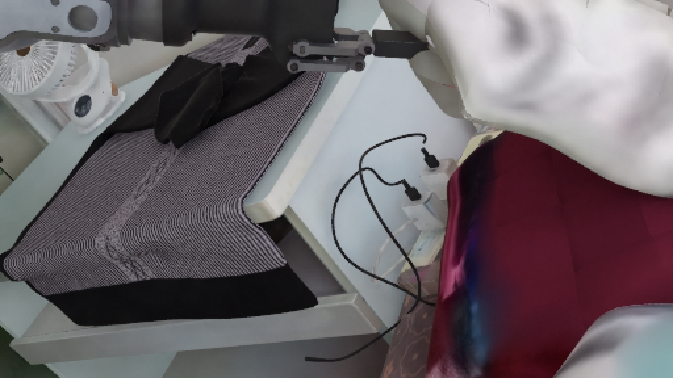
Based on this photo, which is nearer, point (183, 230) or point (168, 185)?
point (183, 230)

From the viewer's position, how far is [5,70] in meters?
1.304

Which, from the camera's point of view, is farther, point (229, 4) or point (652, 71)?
point (652, 71)

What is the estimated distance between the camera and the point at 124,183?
3.292 ft

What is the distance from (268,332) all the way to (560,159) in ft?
1.473

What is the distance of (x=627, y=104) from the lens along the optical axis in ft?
1.740

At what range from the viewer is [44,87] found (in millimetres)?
1271

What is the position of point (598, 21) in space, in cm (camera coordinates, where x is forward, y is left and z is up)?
(53.0, -17.8, 11.4)

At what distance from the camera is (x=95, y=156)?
45.97 inches

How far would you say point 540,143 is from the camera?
70.2 centimetres

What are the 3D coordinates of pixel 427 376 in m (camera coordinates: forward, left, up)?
(0.604, -0.071, -0.145)

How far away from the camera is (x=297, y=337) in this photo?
942 mm

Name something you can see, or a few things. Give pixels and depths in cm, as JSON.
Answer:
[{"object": "black grey sweater", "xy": [112, 234], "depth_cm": 88.7}, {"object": "white charger", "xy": [434, 213], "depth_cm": 83.6}]

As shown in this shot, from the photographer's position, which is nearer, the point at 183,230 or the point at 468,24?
the point at 468,24

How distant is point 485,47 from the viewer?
1.640ft

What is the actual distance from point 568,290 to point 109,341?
0.782 metres

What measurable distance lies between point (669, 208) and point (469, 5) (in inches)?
8.04
